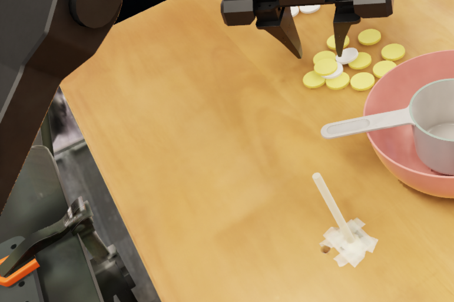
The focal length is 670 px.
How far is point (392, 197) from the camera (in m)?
0.649
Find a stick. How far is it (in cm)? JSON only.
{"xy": [318, 177], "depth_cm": 55.7}
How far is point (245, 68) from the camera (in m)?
0.840
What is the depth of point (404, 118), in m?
0.627
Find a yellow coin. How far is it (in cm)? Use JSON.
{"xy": [328, 67], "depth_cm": 79.1}
